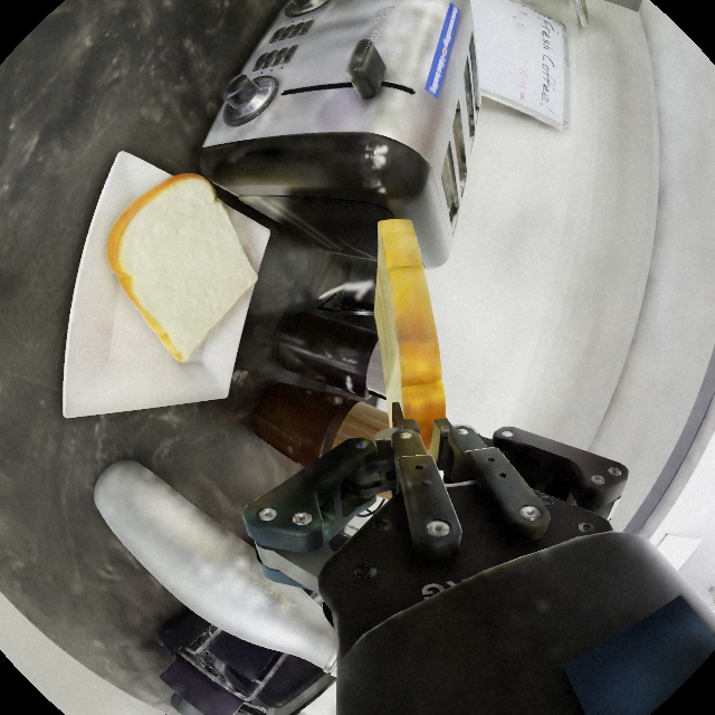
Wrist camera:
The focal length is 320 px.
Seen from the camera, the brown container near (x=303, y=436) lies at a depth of 364 mm.
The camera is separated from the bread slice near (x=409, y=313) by 155 mm.
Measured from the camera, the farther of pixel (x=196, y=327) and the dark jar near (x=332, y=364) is the dark jar near (x=332, y=364).
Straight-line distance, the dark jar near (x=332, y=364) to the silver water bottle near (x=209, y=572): 274 mm.
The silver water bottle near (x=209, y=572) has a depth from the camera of 152 mm.
